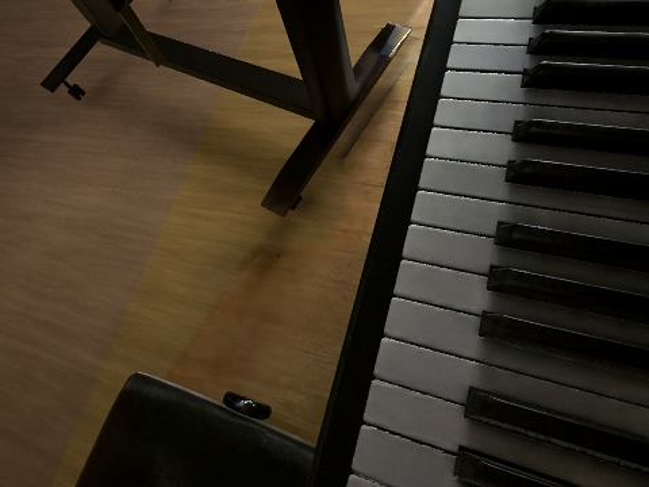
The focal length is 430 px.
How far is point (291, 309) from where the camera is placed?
41.72 inches

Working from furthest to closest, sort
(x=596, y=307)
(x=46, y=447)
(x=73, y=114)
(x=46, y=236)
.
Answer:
(x=73, y=114) → (x=46, y=236) → (x=46, y=447) → (x=596, y=307)

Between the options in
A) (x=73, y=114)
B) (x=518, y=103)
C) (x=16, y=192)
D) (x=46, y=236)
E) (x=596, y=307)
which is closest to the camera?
(x=596, y=307)

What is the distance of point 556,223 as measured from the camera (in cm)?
25.2

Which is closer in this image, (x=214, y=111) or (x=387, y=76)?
(x=387, y=76)

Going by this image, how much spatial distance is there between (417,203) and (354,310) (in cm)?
7.7

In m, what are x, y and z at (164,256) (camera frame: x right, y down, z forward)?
(-0.468, 0.038, 1.202)

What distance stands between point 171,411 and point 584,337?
47.1 cm

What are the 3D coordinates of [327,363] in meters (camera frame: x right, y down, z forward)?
(0.005, 0.277, 0.991)

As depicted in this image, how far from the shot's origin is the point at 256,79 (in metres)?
1.18

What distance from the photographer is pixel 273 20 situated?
148.5 cm

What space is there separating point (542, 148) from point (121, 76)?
168.3 centimetres

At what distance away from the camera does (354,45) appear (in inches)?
53.33

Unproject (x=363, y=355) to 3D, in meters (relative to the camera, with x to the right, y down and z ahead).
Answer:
(0.022, 0.067, 0.259)

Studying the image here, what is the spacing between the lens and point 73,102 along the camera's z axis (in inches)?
61.78

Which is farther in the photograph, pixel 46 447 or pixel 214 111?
pixel 214 111

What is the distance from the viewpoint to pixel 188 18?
160.3cm

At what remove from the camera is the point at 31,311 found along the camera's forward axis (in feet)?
4.03

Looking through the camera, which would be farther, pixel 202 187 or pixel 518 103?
pixel 202 187

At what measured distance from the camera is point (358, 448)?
224 millimetres

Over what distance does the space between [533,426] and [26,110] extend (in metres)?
2.02

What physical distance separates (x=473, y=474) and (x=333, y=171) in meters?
1.03

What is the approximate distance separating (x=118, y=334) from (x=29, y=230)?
0.57 meters
